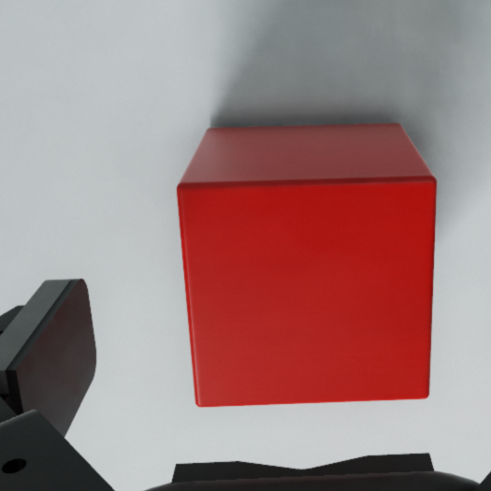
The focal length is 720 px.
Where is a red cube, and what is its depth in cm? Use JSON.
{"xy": [325, 300], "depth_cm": 14.5}
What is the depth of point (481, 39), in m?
0.180
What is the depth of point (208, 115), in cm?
18.4
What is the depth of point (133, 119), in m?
0.184
